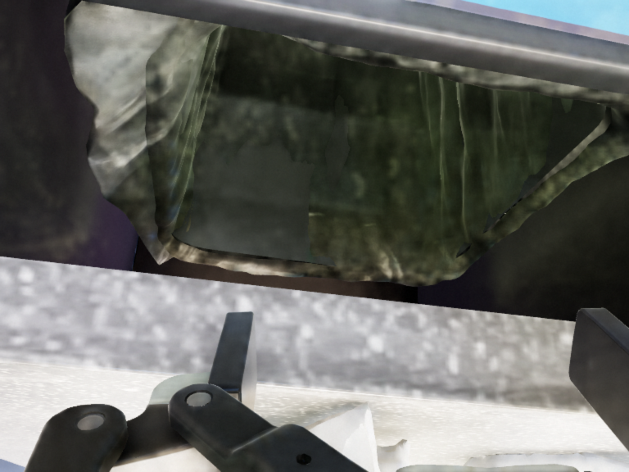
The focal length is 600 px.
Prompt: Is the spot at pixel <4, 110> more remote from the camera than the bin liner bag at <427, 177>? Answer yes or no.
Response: No.

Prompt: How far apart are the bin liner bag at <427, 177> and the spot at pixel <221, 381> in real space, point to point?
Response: 61.7 centimetres.

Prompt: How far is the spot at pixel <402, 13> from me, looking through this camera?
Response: 29.4 centimetres.

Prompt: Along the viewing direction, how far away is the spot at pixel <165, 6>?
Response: 28.5 centimetres.

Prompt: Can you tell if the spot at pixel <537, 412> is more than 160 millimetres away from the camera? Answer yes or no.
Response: Yes.

